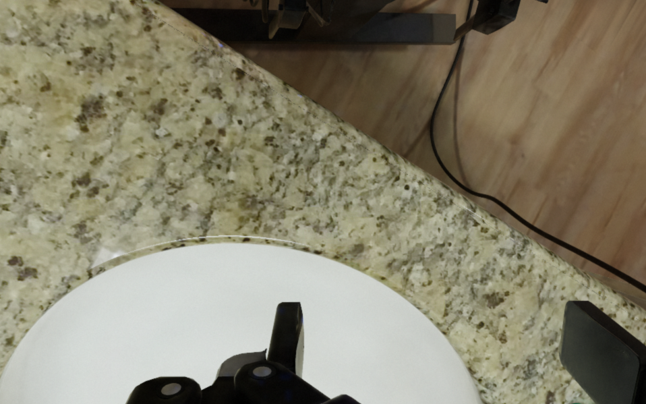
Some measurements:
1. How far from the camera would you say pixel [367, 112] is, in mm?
1239 mm
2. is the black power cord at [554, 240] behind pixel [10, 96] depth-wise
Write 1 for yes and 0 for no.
1
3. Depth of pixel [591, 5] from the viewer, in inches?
52.6 in
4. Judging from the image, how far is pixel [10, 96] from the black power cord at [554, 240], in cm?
74.6 cm
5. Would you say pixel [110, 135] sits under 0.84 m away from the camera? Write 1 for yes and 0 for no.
1
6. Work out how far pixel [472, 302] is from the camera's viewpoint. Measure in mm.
419 mm
